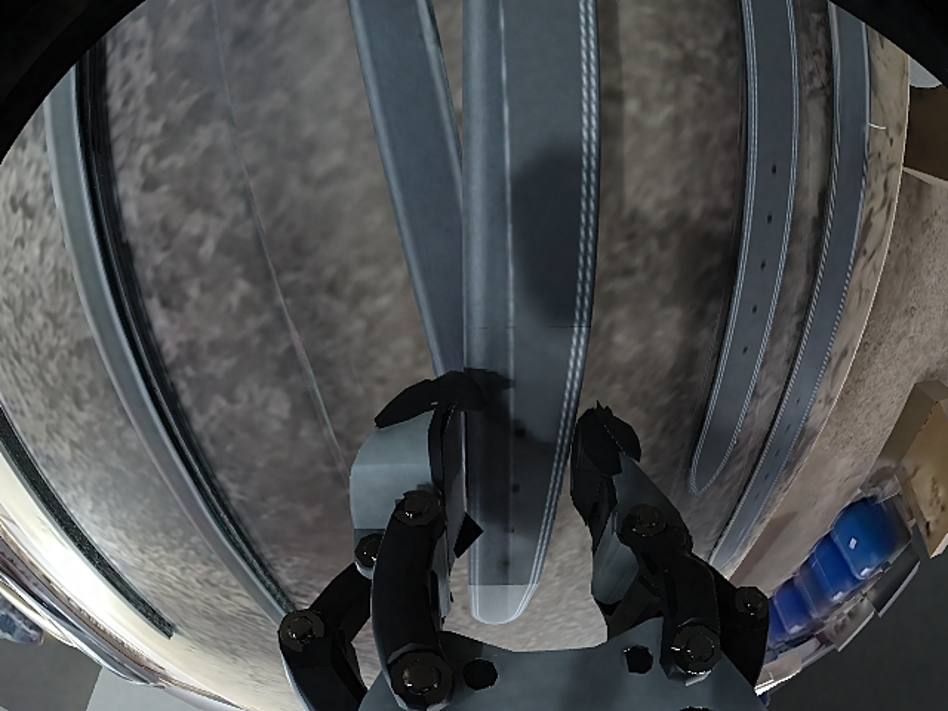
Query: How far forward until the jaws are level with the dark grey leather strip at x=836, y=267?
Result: Depth-wise, along the approach, the dark grey leather strip at x=836, y=267 lies in front of the fingers by 76 millimetres.
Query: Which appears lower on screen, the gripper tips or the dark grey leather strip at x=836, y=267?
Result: In the image, the gripper tips appear lower than the dark grey leather strip at x=836, y=267.
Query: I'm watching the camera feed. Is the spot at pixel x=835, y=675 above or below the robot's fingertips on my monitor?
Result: In the 2D image, the spot at pixel x=835, y=675 is below the robot's fingertips.
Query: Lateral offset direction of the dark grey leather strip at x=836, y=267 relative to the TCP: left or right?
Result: Relative to the gripper, the dark grey leather strip at x=836, y=267 is on the right.
